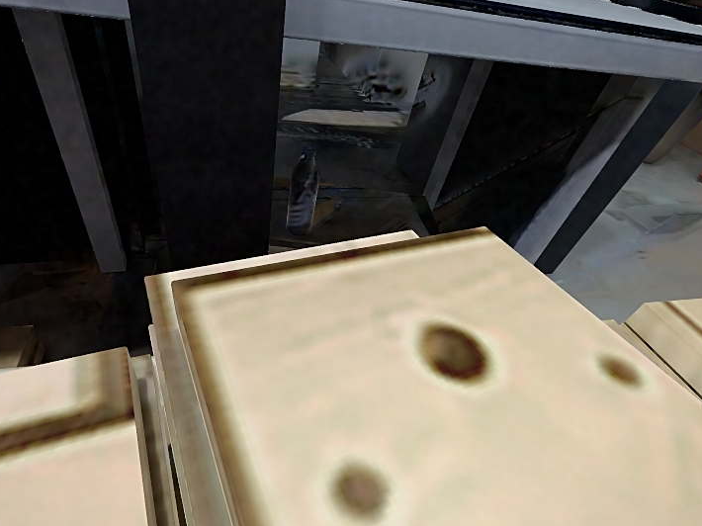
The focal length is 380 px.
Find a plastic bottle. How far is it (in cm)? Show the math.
Position in the image: (306, 203)
Edges: (295, 236), (308, 157)
Size in the image = √((308 − 295)² + (236 − 157)²) = 80 px
True size ≈ 19.7 cm
Distance from the camera = focal length × true size / size in the image = 380 × 19.7 / 80 = 93.6 cm
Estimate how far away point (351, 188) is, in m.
1.17
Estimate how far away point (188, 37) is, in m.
0.36
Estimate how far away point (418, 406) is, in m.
0.07
